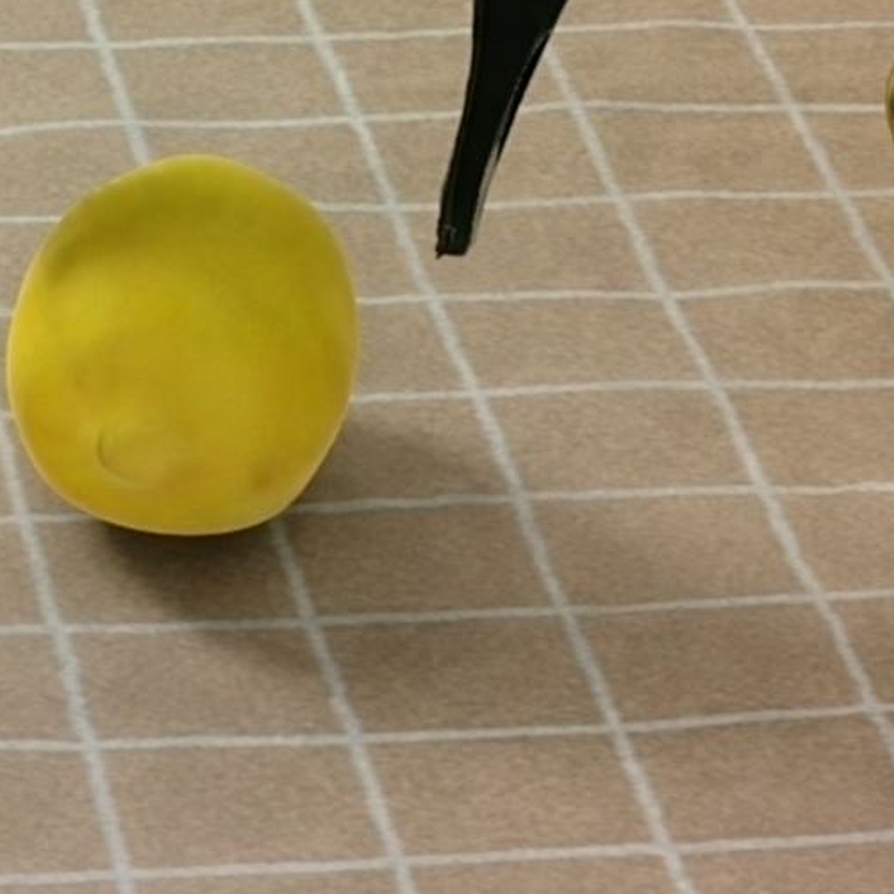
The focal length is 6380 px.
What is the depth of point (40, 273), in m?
1.175
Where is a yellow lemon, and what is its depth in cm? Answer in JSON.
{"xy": [200, 295], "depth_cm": 115.2}
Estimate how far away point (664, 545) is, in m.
1.192
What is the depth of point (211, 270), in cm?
115.6
